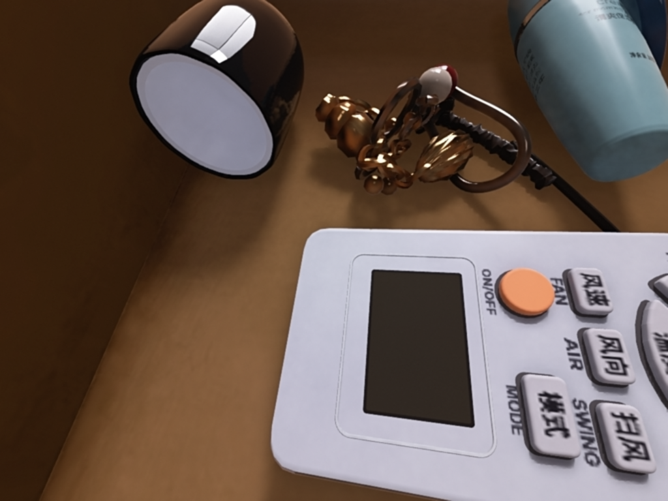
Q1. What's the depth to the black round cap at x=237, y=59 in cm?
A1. 6.3 cm

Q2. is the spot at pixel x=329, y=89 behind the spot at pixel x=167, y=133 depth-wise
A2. yes

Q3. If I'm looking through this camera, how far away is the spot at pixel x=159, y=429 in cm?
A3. 6.1 cm

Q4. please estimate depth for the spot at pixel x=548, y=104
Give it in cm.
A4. 8.3 cm

